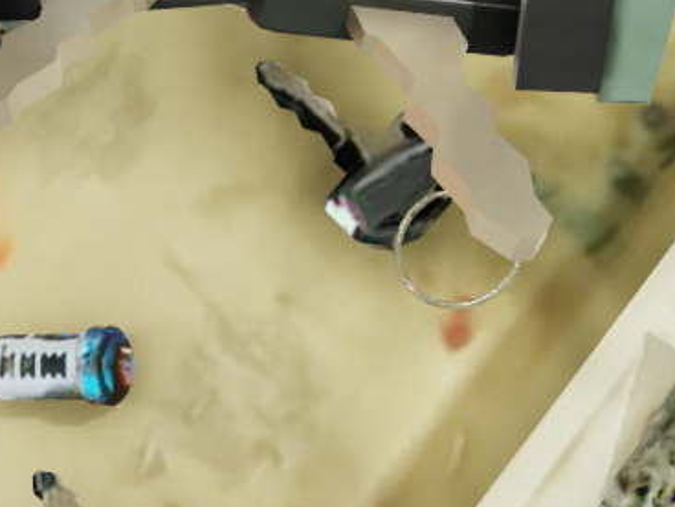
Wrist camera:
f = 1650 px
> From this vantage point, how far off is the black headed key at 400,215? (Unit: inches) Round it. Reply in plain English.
That's 13 in.
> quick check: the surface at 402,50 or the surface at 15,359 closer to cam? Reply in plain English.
The surface at 402,50 is closer to the camera.
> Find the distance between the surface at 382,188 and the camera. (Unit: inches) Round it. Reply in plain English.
13 in.
